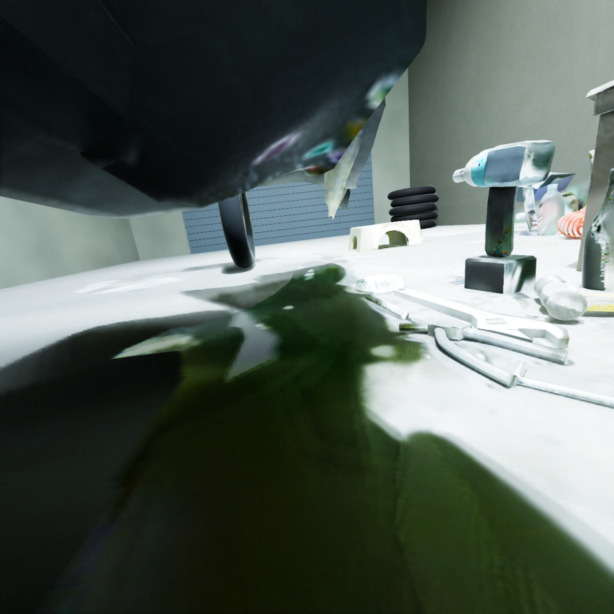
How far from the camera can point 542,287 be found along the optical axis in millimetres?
433

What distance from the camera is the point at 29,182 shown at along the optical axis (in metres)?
0.211

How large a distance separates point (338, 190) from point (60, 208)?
45.9 centimetres

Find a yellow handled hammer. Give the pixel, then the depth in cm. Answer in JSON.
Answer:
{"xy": [560, 292], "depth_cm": 36.6}

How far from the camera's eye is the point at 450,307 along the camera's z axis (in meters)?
0.442

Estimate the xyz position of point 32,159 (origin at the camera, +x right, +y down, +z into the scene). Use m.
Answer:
(-0.172, -0.092, 0.178)

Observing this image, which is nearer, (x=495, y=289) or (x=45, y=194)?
(x=45, y=194)

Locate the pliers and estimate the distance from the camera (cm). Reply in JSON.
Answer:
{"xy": [454, 331], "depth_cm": 35.1}

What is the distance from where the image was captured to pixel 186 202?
231 mm

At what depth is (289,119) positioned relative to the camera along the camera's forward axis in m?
0.179

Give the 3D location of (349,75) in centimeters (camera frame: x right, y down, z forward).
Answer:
(2.5, -13.8, 16.8)

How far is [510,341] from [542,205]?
1.344 meters

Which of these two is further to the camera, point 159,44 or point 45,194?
point 45,194

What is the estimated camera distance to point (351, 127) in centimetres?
21.2

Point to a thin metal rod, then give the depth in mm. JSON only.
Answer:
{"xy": [580, 395], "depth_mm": 225}

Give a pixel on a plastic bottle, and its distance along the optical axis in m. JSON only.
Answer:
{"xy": [552, 211], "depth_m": 1.234}

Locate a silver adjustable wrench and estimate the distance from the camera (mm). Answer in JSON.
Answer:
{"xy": [561, 336], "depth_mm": 308}

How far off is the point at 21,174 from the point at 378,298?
0.471m

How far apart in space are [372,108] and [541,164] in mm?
417

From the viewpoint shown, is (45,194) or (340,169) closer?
(45,194)

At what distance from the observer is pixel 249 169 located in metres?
0.215

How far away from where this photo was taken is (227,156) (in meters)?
0.190
